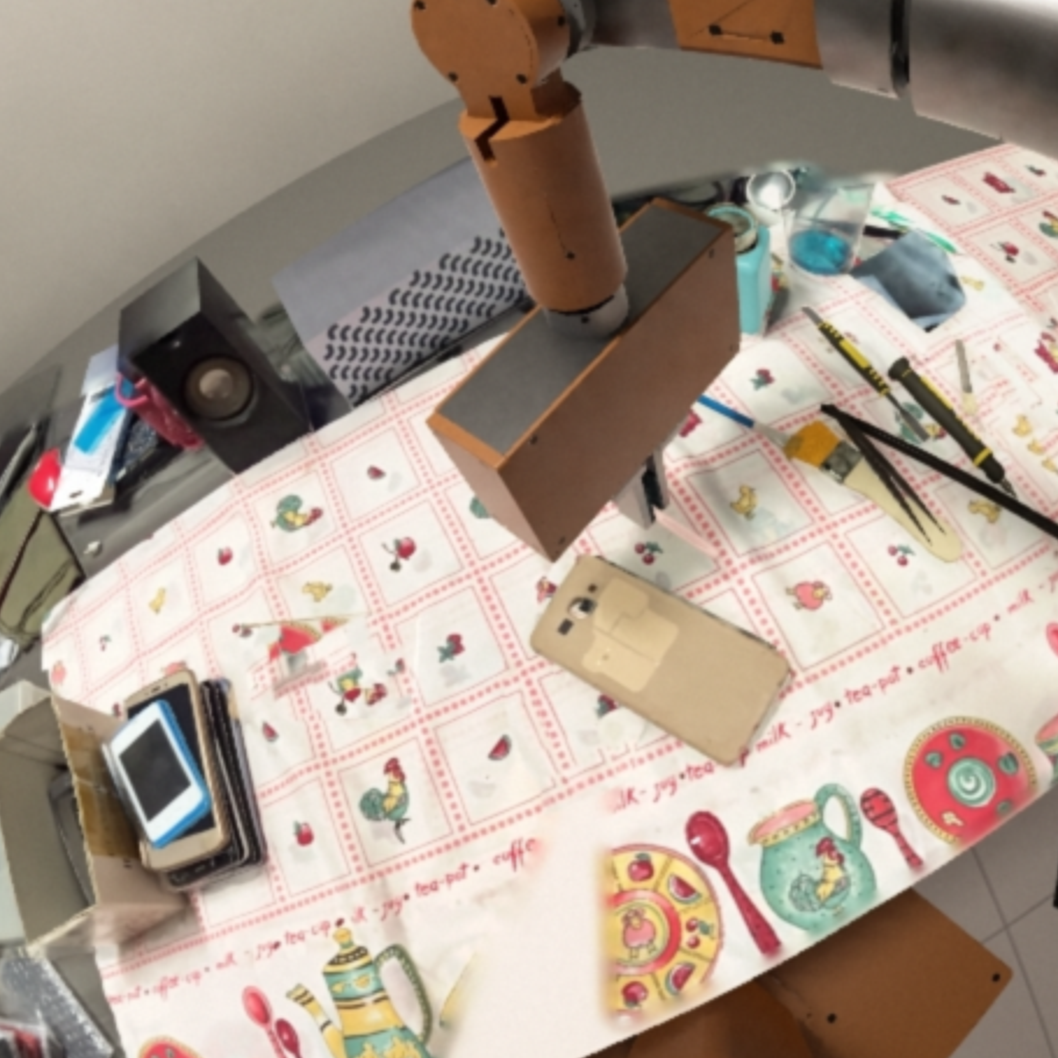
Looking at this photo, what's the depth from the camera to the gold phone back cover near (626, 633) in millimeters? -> 430 mm
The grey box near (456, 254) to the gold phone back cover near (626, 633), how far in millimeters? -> 325 mm
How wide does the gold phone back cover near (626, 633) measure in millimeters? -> 76 mm
